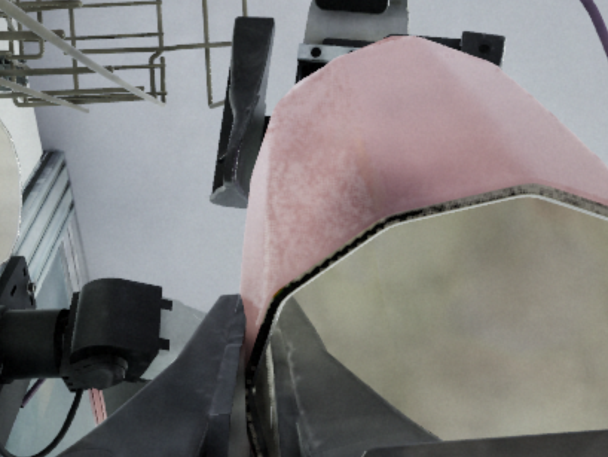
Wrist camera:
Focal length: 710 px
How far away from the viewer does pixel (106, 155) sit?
Its depth is about 35.2 inches.
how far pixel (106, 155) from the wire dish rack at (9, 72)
Straight line: 18.7 inches.
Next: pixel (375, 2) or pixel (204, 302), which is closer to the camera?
Should be pixel (375, 2).
